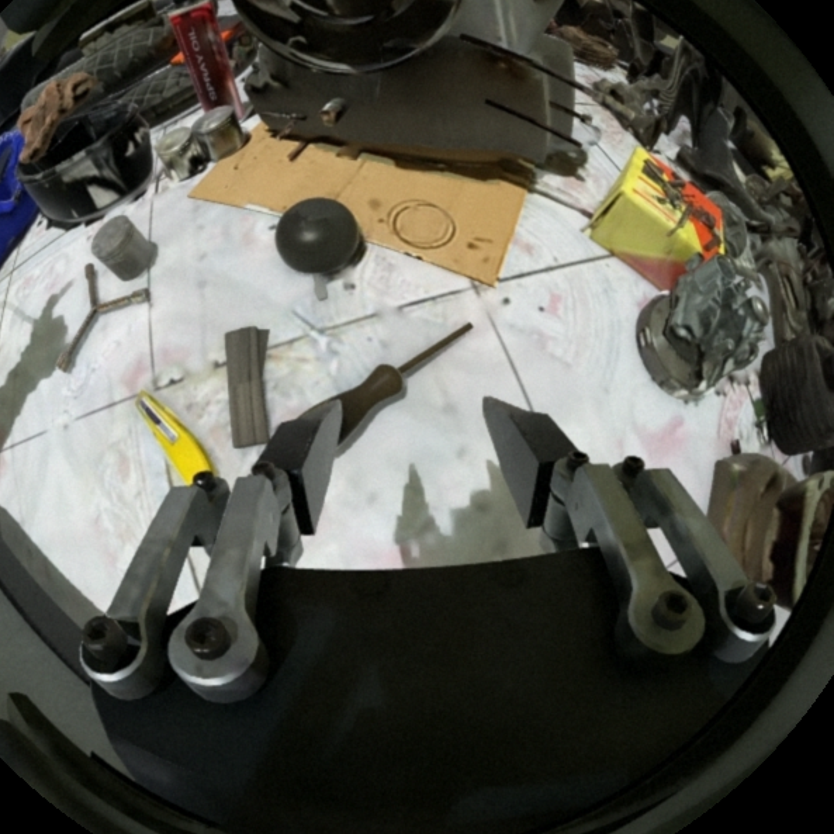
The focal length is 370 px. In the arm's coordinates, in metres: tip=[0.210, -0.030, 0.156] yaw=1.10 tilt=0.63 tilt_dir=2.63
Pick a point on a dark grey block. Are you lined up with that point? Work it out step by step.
Dark grey block: at (248, 422)
Spot straight below the gripper: (401, 447)
Offset right in the picture ≈ -0.118 m
Offset up in the picture ≈ 0.018 m
Picture right, in the arm's axes = (cos(yaw), sin(yaw)) = (cos(1.10), sin(1.10)) = (0.454, 0.891)
Picture up, in the arm's axes = (-sin(yaw), cos(yaw)) = (-0.891, 0.454)
Move = offset right × picture right + offset up × picture up = -0.118 × (0.454, 0.891) + 0.018 × (-0.891, 0.454) = (-0.070, -0.097) m
New position = tip + move = (0.210, -0.030) + (-0.070, -0.097) = (0.140, -0.127) m
Distance to move = √((-0.070)² + (-0.097)²) = 0.120 m
Lined up (within 0.02 m)? 0.120 ≥ 0.02, so no
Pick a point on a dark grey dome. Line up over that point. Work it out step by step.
Dark grey dome: at (335, 231)
Spot straight below the gripper: (401, 447)
Offset right in the picture ≈ -0.051 m
Offset up in the picture ≈ 0.178 m
Picture right, in the arm's axes = (cos(yaw), sin(yaw)) = (cos(1.10), sin(1.10)) = (0.454, 0.891)
Picture up, in the arm's axes = (-sin(yaw), cos(yaw)) = (-0.891, 0.454)
Move = offset right × picture right + offset up × picture up = -0.051 × (0.454, 0.891) + 0.178 × (-0.891, 0.454) = (-0.182, 0.035) m
New position = tip + move = (0.210, -0.030) + (-0.182, 0.035) = (0.028, 0.005) m
Distance to move = √((-0.182)² + 0.035²) = 0.185 m
Lined up before the move (within 0.02 m)? 0.185 ≥ 0.02, so no
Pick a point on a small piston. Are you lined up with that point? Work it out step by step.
Small piston: at (220, 135)
Spot straight below the gripper: (401, 447)
Offset right in the picture ≈ -0.208 m
Offset up in the picture ≈ 0.364 m
Picture right, in the arm's axes = (cos(yaw), sin(yaw)) = (cos(1.10), sin(1.10)) = (0.454, 0.891)
Picture up, in the arm's axes = (-sin(yaw), cos(yaw)) = (-0.891, 0.454)
Move = offset right × picture right + offset up × picture up = -0.208 × (0.454, 0.891) + 0.364 × (-0.891, 0.454) = (-0.419, -0.020) m
New position = tip + move = (0.210, -0.030) + (-0.419, -0.020) = (-0.209, -0.050) m
Distance to move = √((-0.419)² + (-0.020)²) = 0.419 m
Lined up (within 0.02 m)? 0.419 ≥ 0.02, so no
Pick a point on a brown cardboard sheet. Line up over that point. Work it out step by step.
Brown cardboard sheet: at (484, 200)
Spot straight below the gripper: (401, 447)
Offset right in the picture ≈ 0.097 m
Offset up in the picture ≈ 0.249 m
Picture right, in the arm's axes = (cos(yaw), sin(yaw)) = (cos(1.10), sin(1.10)) = (0.454, 0.891)
Picture up, in the arm's axes = (-sin(yaw), cos(yaw)) = (-0.891, 0.454)
Move = offset right × picture right + offset up × picture up = 0.097 × (0.454, 0.891) + 0.249 × (-0.891, 0.454) = (-0.178, 0.199) m
New position = tip + move = (0.210, -0.030) + (-0.178, 0.199) = (0.032, 0.169) m
Distance to move = √((-0.178)² + 0.199²) = 0.267 m
Lined up before the move (within 0.02 m)? 0.267 ≥ 0.02, so no
